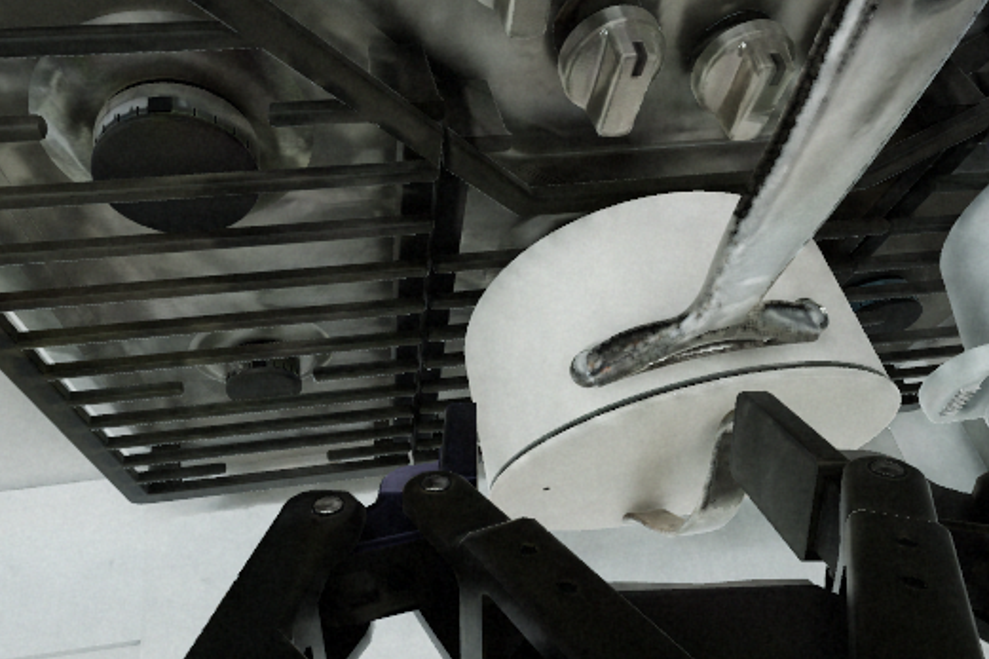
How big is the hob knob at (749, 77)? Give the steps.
True size ≈ 4.7 cm
Edge pixels: (693, 45), (781, 95)
Size in pixels = √((781 − 693)² + (95 − 45)²) = 101 px
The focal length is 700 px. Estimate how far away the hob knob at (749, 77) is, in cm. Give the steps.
Depth = focal length × true size / size in pixels = 700 × 4.7 / 101 = 32.6 cm
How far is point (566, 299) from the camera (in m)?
0.31
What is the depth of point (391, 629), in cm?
61.2
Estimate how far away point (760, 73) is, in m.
0.29
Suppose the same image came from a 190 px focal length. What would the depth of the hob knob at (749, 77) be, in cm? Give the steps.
Depth = focal length × true size / size in pixels = 190 × 4.7 / 101 = 8.8 cm
